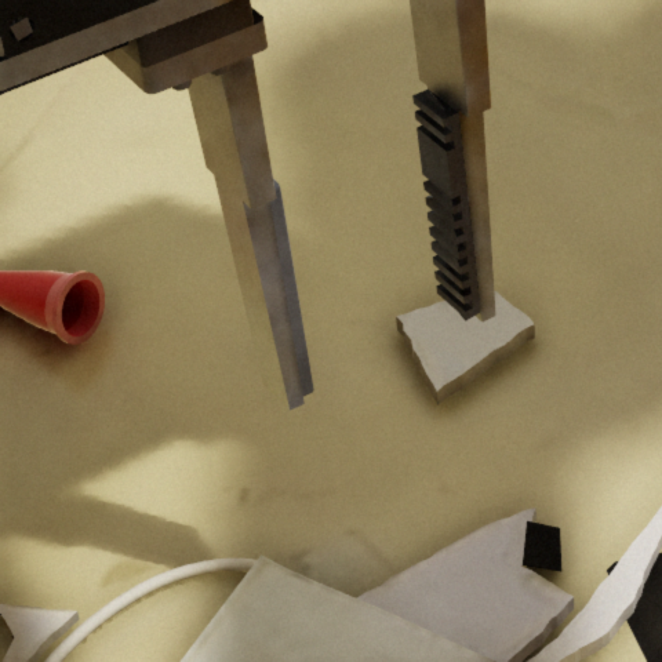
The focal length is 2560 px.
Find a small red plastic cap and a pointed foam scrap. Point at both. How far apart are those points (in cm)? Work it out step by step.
Small red plastic cap: at (43, 308), depth ≈ 63.7 cm
Pointed foam scrap: at (25, 633), depth ≈ 57.7 cm
Gap in the image plane ≈ 7.4 cm
Depth gap = 63.7 - 57.7 = 6.0 cm
Straight-line distance = √(gap in the image plane² + depth gap²) = √(7.4² + 6.0²) = 9.5 cm
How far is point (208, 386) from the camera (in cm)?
63.3
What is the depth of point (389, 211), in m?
0.674
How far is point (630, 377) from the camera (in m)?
0.629
